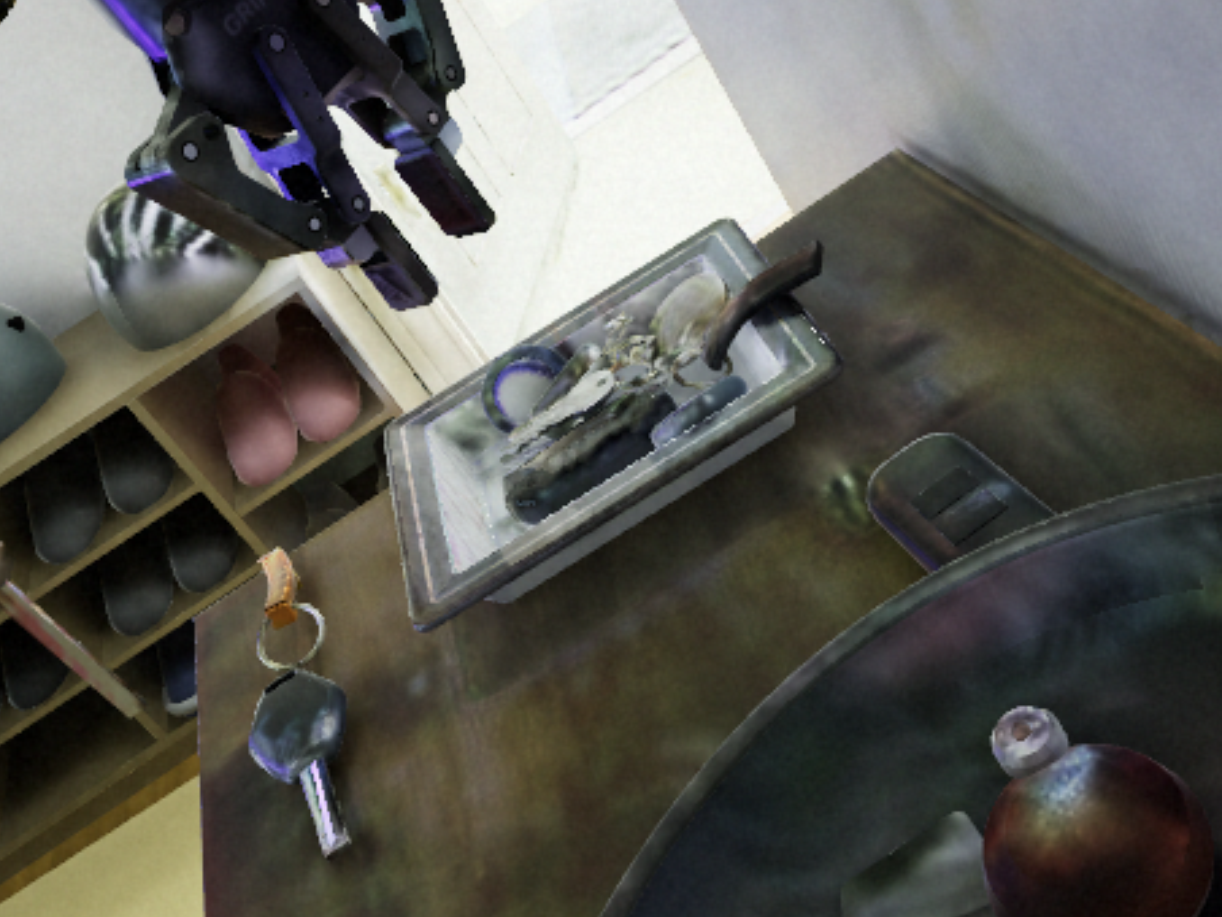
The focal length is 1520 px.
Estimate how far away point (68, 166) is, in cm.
196.7
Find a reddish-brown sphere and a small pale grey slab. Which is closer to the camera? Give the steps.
Reddish-brown sphere: at (1101, 850), depth ≈ 29.2 cm
Small pale grey slab: at (882, 910), depth ≈ 33.1 cm
Compare the depths: 29.2 < 33.1
Closer: reddish-brown sphere
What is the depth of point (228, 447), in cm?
190.2
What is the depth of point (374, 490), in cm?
216.6
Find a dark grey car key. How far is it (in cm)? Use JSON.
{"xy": [290, 753], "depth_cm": 49.6}
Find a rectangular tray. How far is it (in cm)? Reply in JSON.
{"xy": [487, 545], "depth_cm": 54.2}
